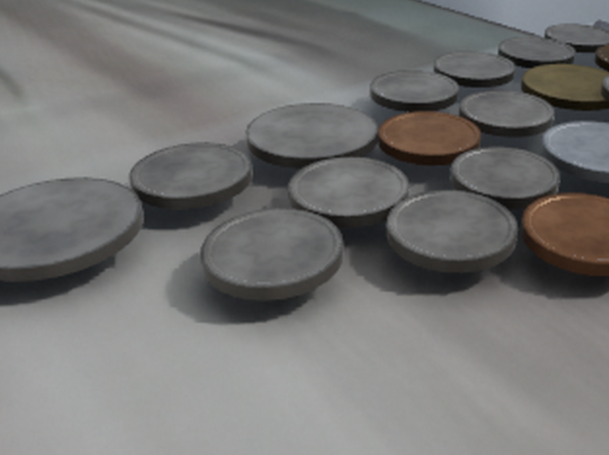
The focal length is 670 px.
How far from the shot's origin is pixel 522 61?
15.3 centimetres

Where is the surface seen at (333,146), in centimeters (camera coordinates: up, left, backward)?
(1.4, -0.5, -11.8)

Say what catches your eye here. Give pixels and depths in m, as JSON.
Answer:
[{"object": "silver coin", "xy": [582, 37], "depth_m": 0.165}]

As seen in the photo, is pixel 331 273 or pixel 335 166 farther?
pixel 335 166

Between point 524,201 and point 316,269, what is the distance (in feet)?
0.117

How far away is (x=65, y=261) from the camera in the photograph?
0.306 feet

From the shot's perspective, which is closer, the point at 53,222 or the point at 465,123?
the point at 53,222

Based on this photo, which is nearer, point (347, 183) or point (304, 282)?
point (304, 282)

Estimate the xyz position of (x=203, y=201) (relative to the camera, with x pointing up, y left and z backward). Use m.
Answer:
(0.004, 0.015, -0.106)

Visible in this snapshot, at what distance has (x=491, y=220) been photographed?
95 millimetres

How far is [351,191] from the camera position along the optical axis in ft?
0.343

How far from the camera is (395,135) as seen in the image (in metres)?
0.121

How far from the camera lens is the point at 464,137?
119mm

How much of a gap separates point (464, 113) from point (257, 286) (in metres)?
0.063

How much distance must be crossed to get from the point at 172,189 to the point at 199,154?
12 mm

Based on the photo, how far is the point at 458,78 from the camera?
144 millimetres

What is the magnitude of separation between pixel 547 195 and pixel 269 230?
0.142 feet

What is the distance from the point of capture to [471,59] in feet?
0.505
